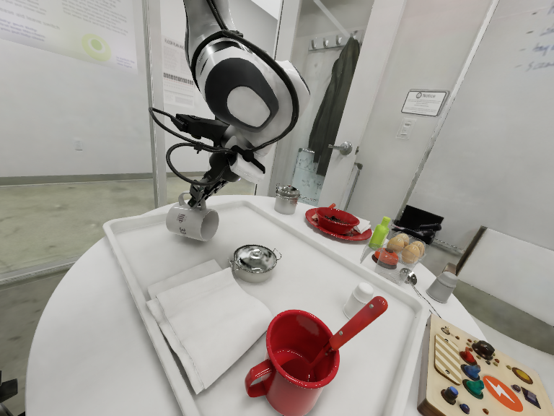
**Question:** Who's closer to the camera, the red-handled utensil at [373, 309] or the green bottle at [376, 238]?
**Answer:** red-handled utensil

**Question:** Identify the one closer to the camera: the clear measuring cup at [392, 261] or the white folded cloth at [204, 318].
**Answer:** white folded cloth

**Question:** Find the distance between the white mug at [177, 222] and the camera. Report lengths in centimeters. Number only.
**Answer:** 46.5

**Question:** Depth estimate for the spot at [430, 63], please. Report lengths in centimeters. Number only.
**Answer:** 110.6

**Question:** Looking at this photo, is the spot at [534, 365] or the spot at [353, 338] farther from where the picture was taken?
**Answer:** spot at [534, 365]

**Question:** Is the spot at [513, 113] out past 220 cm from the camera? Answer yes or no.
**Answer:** no

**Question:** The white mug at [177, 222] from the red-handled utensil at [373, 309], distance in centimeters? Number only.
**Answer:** 42.7

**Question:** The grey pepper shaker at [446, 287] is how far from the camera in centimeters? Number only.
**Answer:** 46.8

